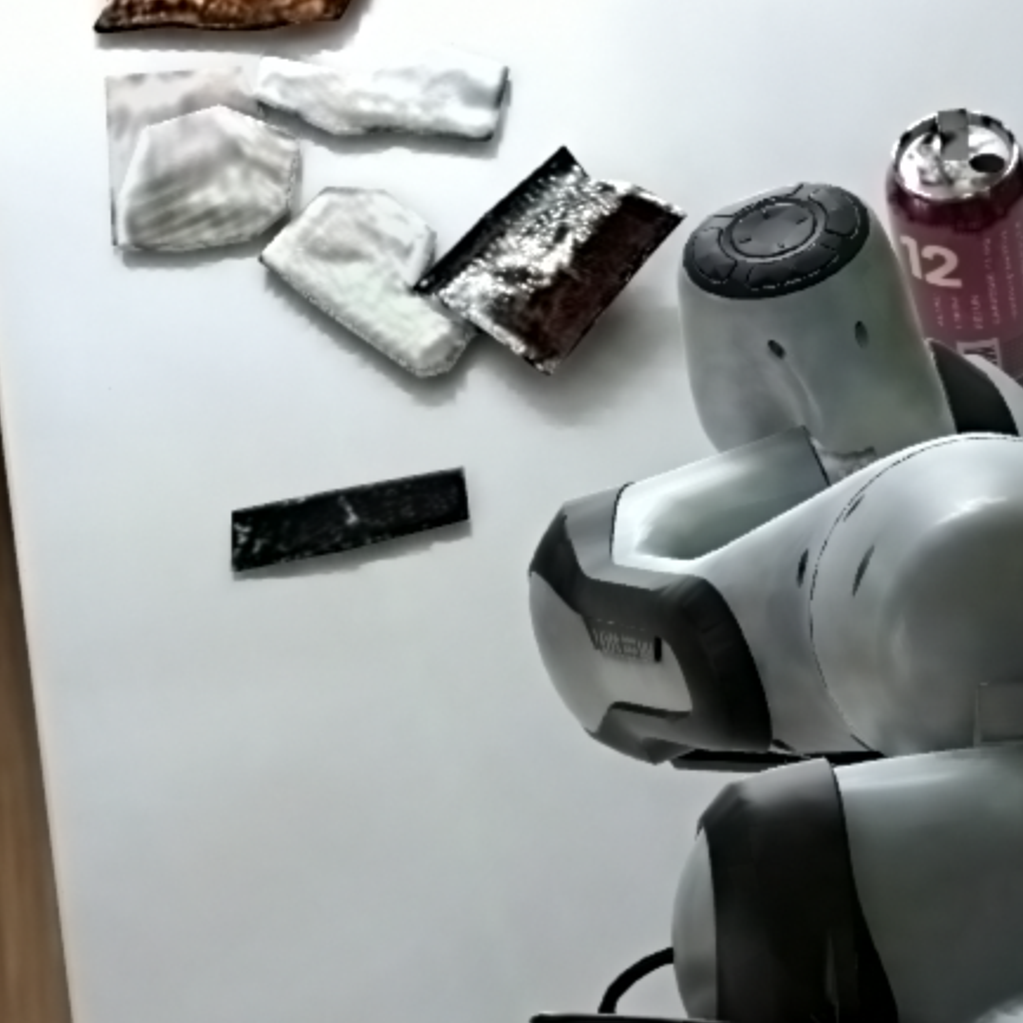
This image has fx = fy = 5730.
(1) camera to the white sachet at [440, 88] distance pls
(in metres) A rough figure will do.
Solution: The white sachet at [440, 88] sits about 2.8 m away.
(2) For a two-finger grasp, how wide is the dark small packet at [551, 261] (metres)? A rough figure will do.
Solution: Looks like 0.1 m.
